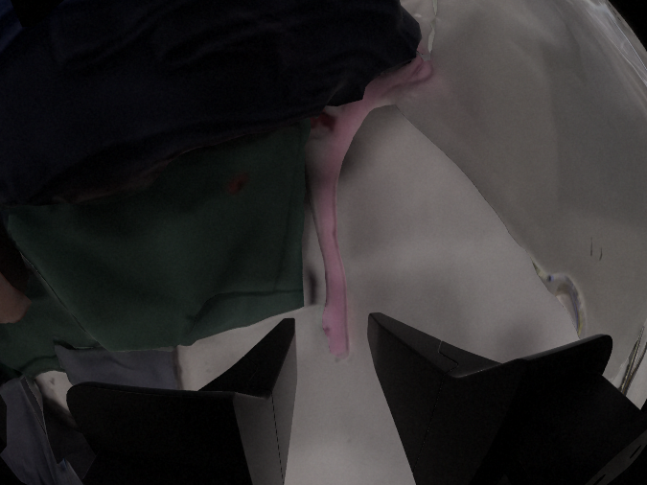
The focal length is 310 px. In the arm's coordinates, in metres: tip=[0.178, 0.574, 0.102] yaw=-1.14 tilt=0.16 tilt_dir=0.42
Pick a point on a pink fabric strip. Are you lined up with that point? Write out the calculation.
Pink fabric strip: pixel (332, 146)
Going straight down, the gripper lands at: (322, 303)
Offset right in the image ≈ 0.008 m
Offset up in the image ≈ 0.073 m
Image right, in the arm's axes = (cos(yaw), sin(yaw)) = (cos(-1.14), sin(-1.14)) = (0.418, -0.909)
Image up, in the arm's axes = (-sin(yaw), cos(yaw)) = (0.909, 0.418)
Move = offset right * image right + offset up * image up = 0.008 * (0.418, -0.909) + 0.073 * (0.909, 0.418) = (0.070, 0.023) m
Target = tip + move = (0.178, 0.574) + (0.070, 0.023) = (0.248, 0.597) m
Length of the move = sqrt(0.070^2 + 0.023^2) = 0.074 m
Lined up (within 0.02 m)? 0.074 >= 0.02, so no
